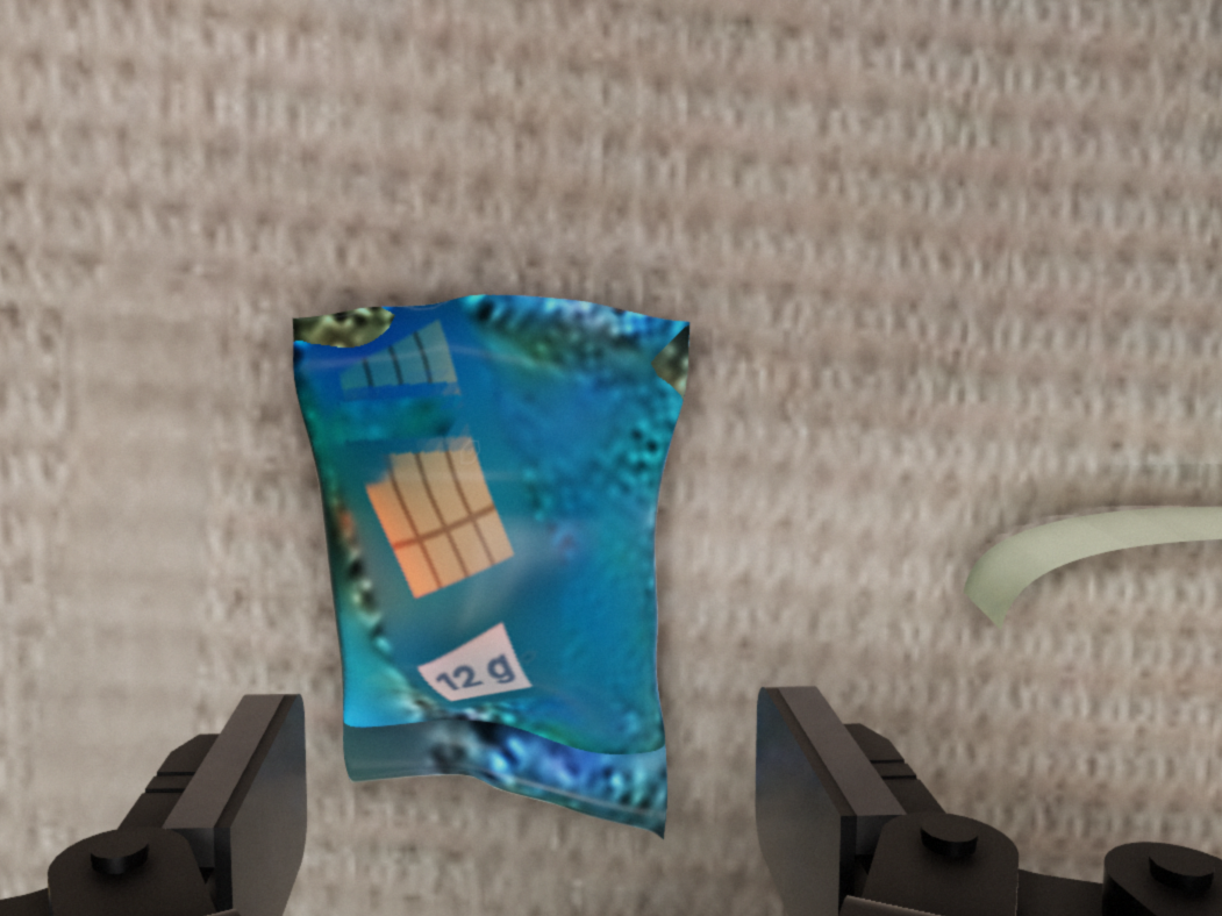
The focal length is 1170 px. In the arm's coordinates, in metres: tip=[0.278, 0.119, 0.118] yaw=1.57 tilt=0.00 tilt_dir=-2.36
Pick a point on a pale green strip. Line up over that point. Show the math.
Pale green strip: at (1055, 542)
Spot straight below the gripper: (528, 650)
Offset right in the image ≈ 0.091 m
Offset up in the image ≈ 0.016 m
Image right, in the arm's axes = (cos(yaw), sin(yaw)) = (cos(1.57), sin(1.57)) = (0.001, 1.000)
Image up, in the arm's axes = (-sin(yaw), cos(yaw)) = (-1.000, 0.001)
Move = offset right * image right + offset up * image up = 0.091 * (0.001, 1.000) + 0.016 * (-1.000, 0.001) = (-0.016, 0.091) m
New position = tip + move = (0.278, 0.119) + (-0.016, 0.091) = (0.262, 0.210) m
Length of the move = sqrt((-0.016)^2 + 0.091^2) = 0.092 m
Lined up already (within 0.02 m)? 0.092 >= 0.02, so no
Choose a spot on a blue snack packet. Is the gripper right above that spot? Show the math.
Blue snack packet: at (415, 428)
Spot straight below the gripper: (528, 650)
Offset right in the image ≈ -0.018 m
Offset up in the image ≈ 0.037 m
Image right, in the arm's axes = (cos(yaw), sin(yaw)) = (cos(1.57), sin(1.57)) = (0.001, 1.000)
Image up, in the arm's axes = (-sin(yaw), cos(yaw)) = (-1.000, 0.001)
Move = offset right * image right + offset up * image up = -0.018 * (0.001, 1.000) + 0.037 * (-1.000, 0.001) = (-0.037, -0.018) m
New position = tip + move = (0.278, 0.119) + (-0.037, -0.018) = (0.241, 0.101) m
Length of the move = sqrt((-0.037)^2 + (-0.018)^2) = 0.041 m
Lined up (within 0.02 m)? 0.041 >= 0.02, so no
